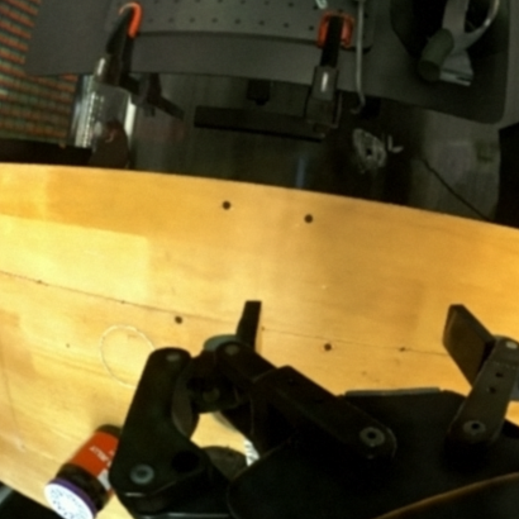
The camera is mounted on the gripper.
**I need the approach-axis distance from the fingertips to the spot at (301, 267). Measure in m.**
Approx. 0.180 metres.

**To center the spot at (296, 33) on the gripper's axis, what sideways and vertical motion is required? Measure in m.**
In the gripper frame, pointing the fingers straight at the spot at (296, 33) calls for a shift of 0.022 metres to the left and 0.192 metres up.

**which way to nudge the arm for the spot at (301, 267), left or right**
Pretty sure it's left.

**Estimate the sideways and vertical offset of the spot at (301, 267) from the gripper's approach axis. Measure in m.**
Go 0.018 metres to the left and 0.041 metres down.

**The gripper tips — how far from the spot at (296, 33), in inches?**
11.4 inches in a straight line.

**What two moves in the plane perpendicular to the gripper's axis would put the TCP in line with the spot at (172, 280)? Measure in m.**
Aligning the claw with the spot at (172, 280) in gripper coordinates takes 0.152 metres to the left and 0.058 metres down.

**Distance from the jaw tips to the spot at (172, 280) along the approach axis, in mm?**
Roughly 189 millimetres ahead of the tips.

